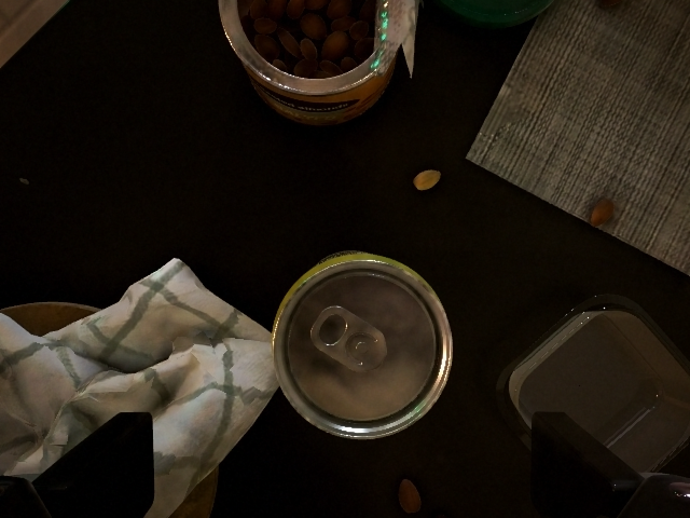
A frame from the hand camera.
Give me the depth of the open can @ [370, 82]. Reply in plain English.
=> The open can @ [370, 82] appears at a camera distance of 0.254 m.
Straight-line distance, the spilt almond @ [409, 492] to the open can @ [370, 82]? Reply in plain English.
=> In the real scene, the spilt almond @ [409, 492] and the open can @ [370, 82] are separated by 0.219 m, point to point.
Less than 0.3 m between the lens and the drink can @ [373, 363]? Return a boolean.
=> True
What distance is the spot at [681, 53] from the camera at? Reply in plain English.
=> The spot at [681, 53] appears at a camera distance of 0.305 m.
what depth is the spilt almond @ [409, 492] at
Reply in plain English.
=> Looking through the camera, the spilt almond @ [409, 492] is about 0.303 m away.
How far off is the spot at [589, 148] from whoever took this picture? Reply in plain English.
=> The distance between the camera and the spot at [589, 148] comes out to 0.305 m.
In this picture, how far from the camera is the spot at [94, 254]? Reply in plain English.
=> From the look of it, the spot at [94, 254] is 0.305 m from the camera.
